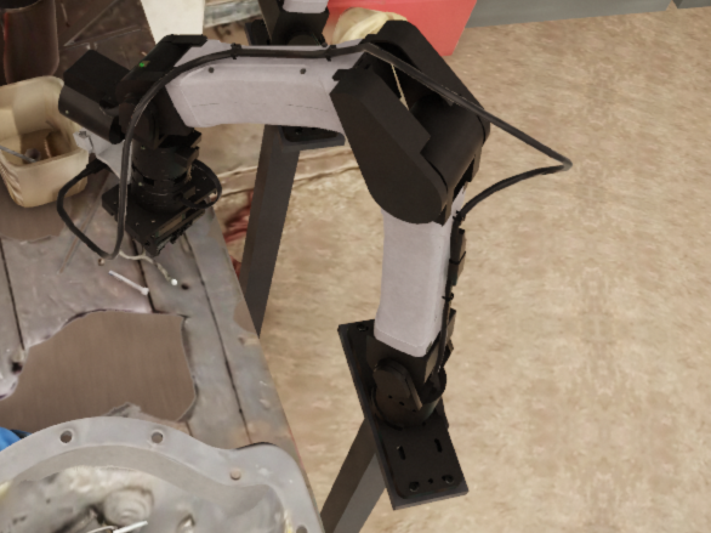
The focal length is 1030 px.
- The spot at (109,132) is how far from the camera?
A. 7 inches B. 12 inches C. 21 inches D. 37 inches
- D
- For this image, determine the depth of the spot at (239,289).
A. 45 inches B. 26 inches C. 15 inches D. 9 inches
- A
- Estimate the distance from the camera to the spot at (106,308).
A. 20 inches B. 43 inches C. 9 inches D. 4 inches
- B
- which is nearer, the spot at (125,375) or the spot at (365,483)
A. the spot at (125,375) B. the spot at (365,483)
- A
- In this image, which is closer: the spot at (96,488) or the spot at (163,356)?
A. the spot at (163,356) B. the spot at (96,488)
- B
